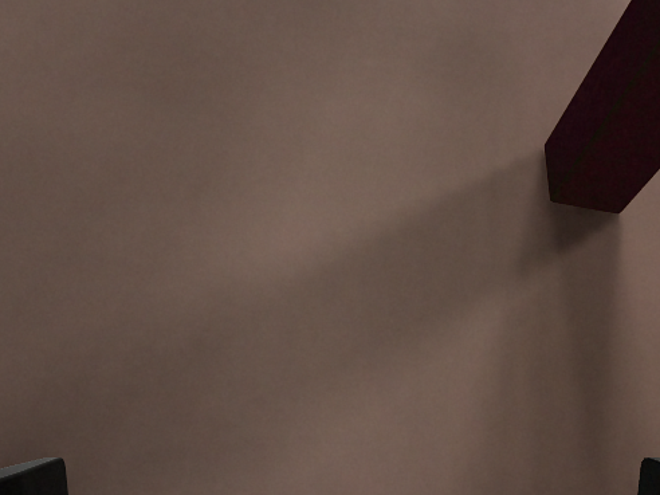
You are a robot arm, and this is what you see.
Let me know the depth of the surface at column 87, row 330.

about 249 millimetres

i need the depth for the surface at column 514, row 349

about 276 millimetres

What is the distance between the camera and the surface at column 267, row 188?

about 293 millimetres

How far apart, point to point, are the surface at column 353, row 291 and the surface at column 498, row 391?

about 58 millimetres

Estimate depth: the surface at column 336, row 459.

about 242 millimetres

